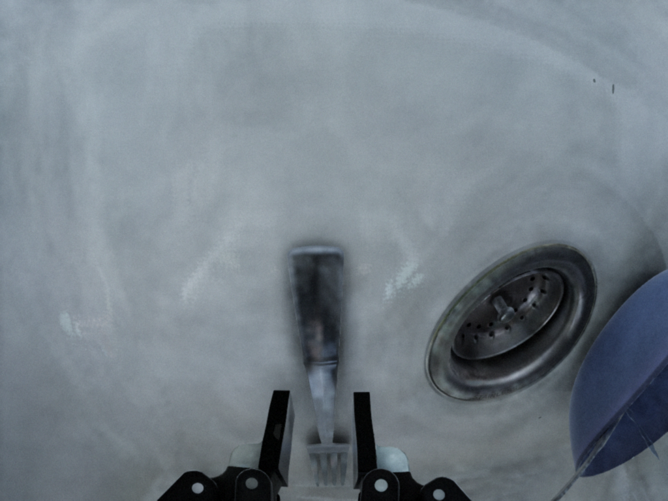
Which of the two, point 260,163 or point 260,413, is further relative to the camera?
point 260,413

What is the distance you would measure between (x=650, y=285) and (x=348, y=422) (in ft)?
0.65

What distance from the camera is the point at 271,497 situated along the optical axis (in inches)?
2.60

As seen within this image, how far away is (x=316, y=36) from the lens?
0.238 ft

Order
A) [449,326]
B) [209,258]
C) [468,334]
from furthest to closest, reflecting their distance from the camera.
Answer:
[468,334], [449,326], [209,258]

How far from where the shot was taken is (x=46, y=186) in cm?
7.7

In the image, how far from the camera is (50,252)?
8.6cm

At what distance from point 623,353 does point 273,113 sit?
0.625ft

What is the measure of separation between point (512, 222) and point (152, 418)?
0.23 metres

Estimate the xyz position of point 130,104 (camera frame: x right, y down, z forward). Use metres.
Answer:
(-0.074, -0.053, 0.078)

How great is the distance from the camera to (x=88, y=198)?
0.296ft

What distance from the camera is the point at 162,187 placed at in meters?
0.09

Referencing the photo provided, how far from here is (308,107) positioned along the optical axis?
83 millimetres

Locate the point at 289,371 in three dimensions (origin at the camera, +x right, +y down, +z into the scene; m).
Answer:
(-0.022, 0.059, 0.133)

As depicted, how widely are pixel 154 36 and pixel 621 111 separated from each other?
0.20 meters

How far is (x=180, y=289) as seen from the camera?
11.0 centimetres

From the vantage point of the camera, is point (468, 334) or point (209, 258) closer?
point (209, 258)
